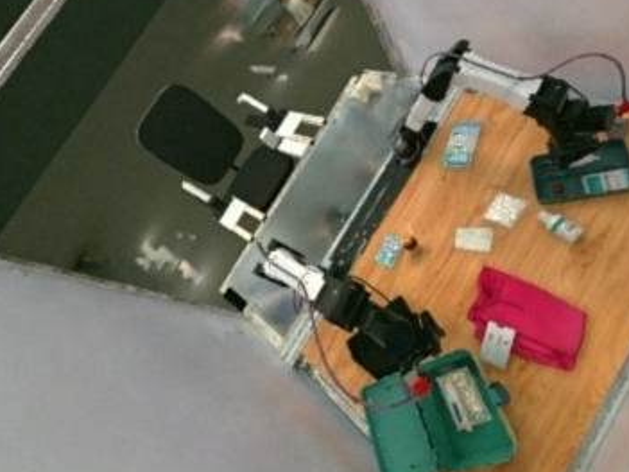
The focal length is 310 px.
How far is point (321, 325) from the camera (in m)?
1.08
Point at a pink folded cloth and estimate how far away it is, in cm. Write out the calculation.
Location: (540, 314)
Edges: (512, 355), (540, 287)
Apparent size = sqrt((540 - 512)^2 + (355 - 287)^2) = 74 px
Actual size: about 18.3 cm
Distance from the camera = focal length * actual size / apparent size = 310 * 18.3 / 74 = 76.7 cm
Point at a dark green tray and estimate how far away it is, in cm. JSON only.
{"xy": [615, 151], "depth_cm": 83.3}
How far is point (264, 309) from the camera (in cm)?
123.9
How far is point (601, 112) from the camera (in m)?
0.65
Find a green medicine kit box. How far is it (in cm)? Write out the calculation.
Location: (418, 454)
Edges: (369, 433), (510, 397)
Apparent size = sqrt((510 - 369)^2 + (433 - 397)^2) = 146 px
Actual size: about 35.5 cm
Distance from the camera = focal length * actual size / apparent size = 310 * 35.5 / 146 = 75.4 cm
